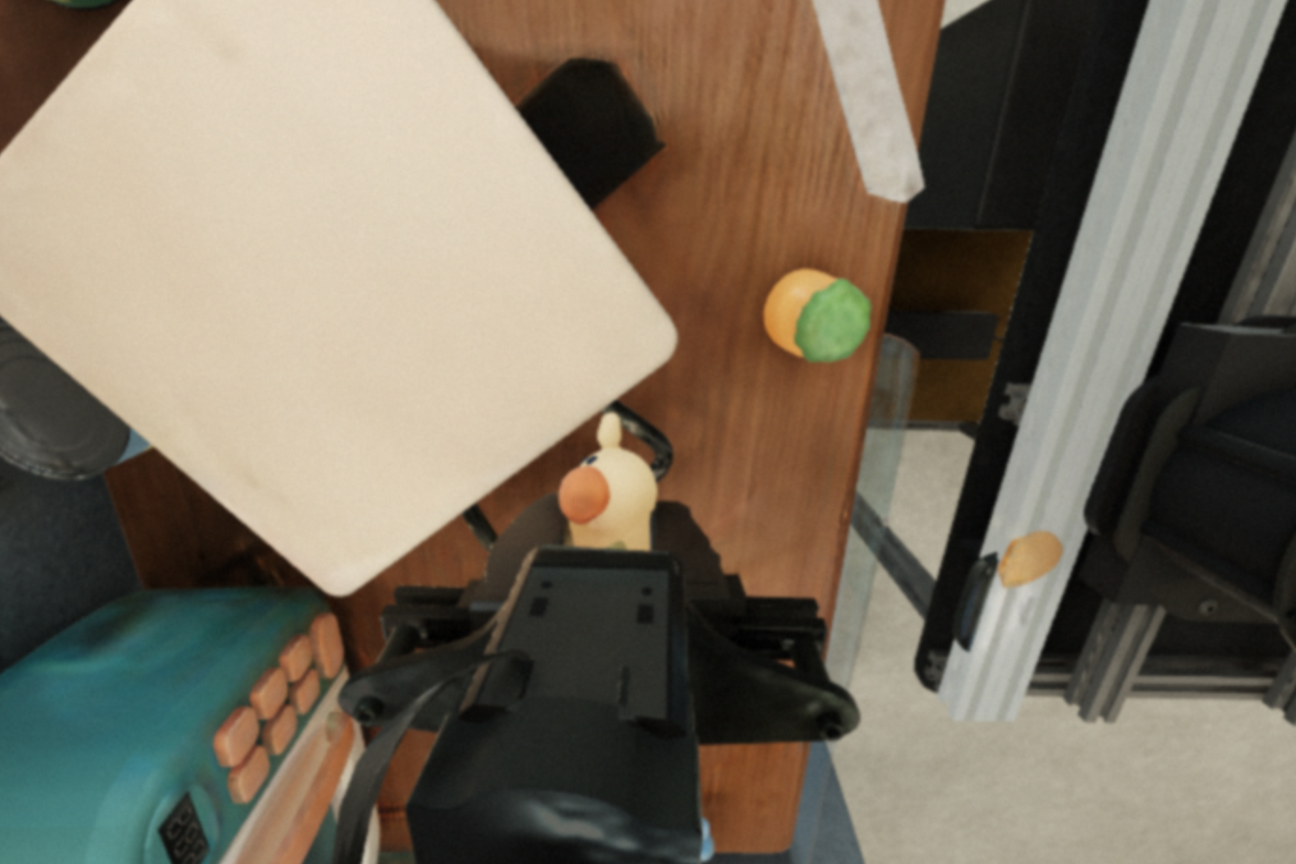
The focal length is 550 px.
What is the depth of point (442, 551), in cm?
30.0
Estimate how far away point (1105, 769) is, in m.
1.288
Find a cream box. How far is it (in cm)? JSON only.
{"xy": [277, 149], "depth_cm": 14.1}
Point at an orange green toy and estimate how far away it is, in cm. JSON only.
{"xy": [816, 303], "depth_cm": 21.6}
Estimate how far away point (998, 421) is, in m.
0.305
